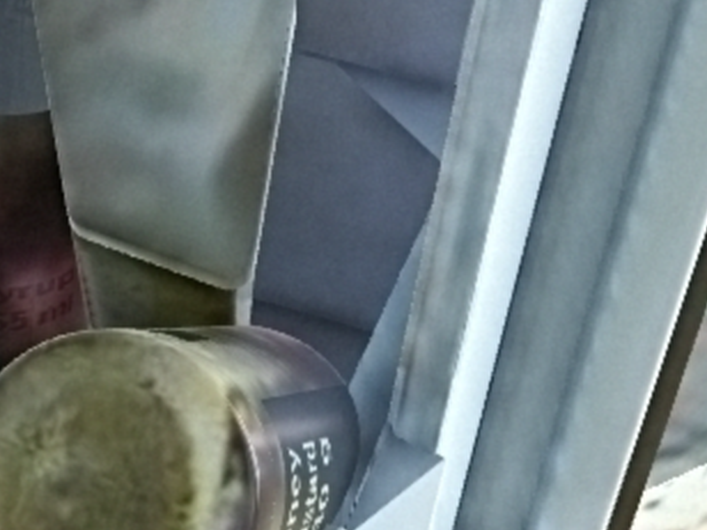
est. distance the point at [109, 469] to the container at [187, 106]: 3.5 in.
est. distance the point at [99, 136] to the point at [455, 191]: 3.1 in.
est. distance the point at [297, 88] to the point at [531, 141]: 5.6 in.
est. distance the point at [627, 24] to the point at [653, 127]: 0.9 in.
proximity winner the point at [109, 469] vs the point at [99, 136]: The point at [109, 469].
